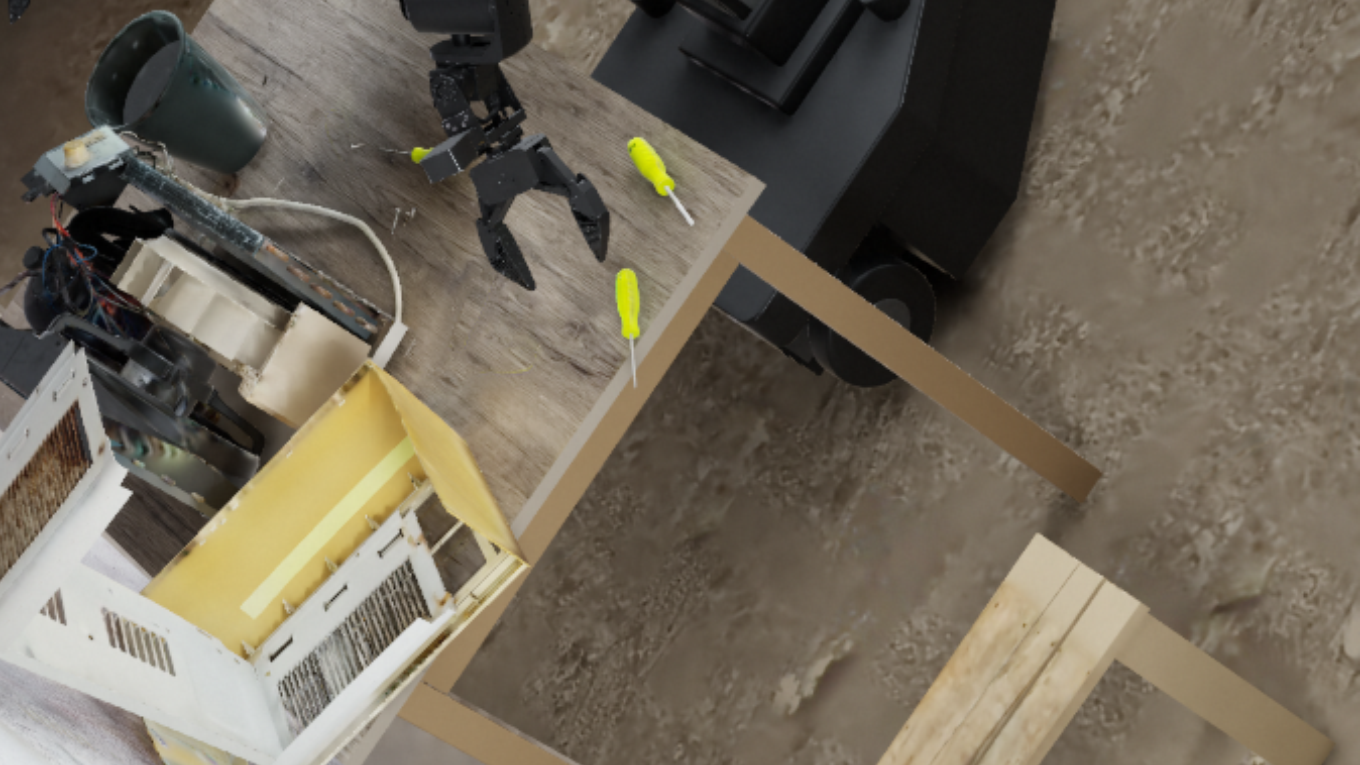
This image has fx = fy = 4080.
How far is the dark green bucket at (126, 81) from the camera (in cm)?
509.4
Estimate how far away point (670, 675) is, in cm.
539.0
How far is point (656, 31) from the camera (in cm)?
548.0
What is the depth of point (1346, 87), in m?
5.011
